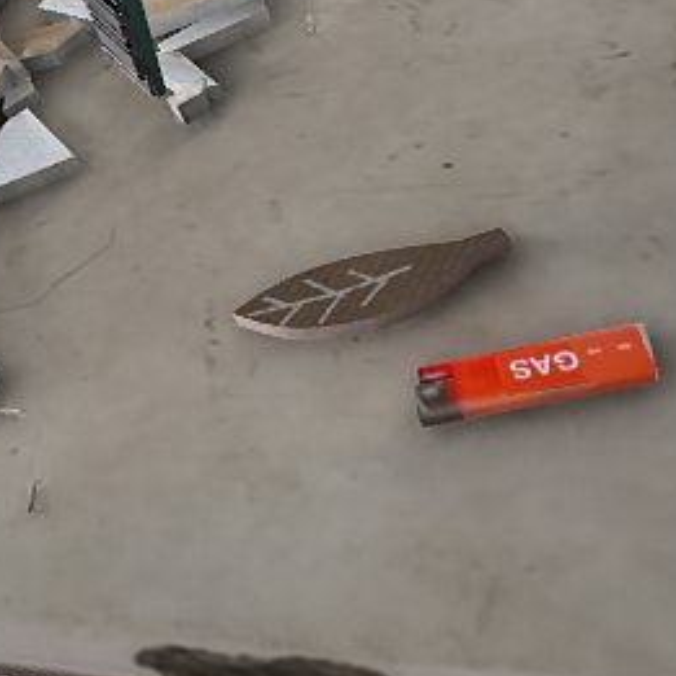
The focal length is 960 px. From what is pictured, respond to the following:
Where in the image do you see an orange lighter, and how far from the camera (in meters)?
(571, 356), 0.344 meters

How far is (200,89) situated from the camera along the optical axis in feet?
1.558

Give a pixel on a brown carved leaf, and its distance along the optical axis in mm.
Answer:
(369,283), 388 mm

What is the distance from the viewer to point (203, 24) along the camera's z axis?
0.503 metres

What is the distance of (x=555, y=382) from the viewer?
13.39 inches

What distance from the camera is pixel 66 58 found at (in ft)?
1.751
